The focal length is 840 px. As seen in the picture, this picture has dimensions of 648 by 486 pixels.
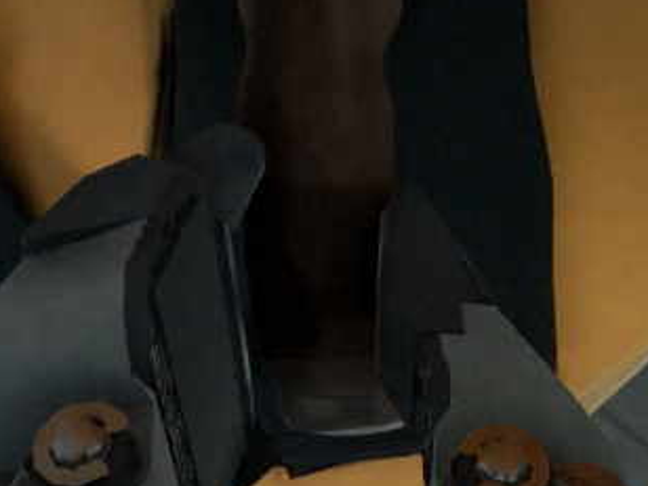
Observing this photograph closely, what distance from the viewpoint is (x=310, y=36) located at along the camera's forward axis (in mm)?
123

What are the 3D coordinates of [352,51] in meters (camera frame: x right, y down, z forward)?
(0.004, -0.029, 0.123)

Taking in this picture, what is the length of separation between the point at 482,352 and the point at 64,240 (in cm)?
5.1

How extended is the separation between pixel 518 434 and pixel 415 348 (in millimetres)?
24

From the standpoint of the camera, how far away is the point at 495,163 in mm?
200

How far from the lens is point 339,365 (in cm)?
14.4

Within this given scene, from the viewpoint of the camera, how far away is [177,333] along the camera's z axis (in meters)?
0.10

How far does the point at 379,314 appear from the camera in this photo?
0.386 feet

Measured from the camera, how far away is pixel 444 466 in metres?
0.09

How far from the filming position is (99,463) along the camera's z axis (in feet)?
0.25

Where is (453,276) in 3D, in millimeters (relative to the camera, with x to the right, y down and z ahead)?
(17, 4, 113)

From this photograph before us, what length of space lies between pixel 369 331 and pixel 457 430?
0.04 m

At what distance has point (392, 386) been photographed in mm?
122

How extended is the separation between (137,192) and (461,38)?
0.363ft

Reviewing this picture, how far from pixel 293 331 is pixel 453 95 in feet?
0.26

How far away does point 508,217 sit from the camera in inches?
8.19

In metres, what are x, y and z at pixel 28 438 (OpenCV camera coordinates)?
(-0.031, 0.020, 0.091)
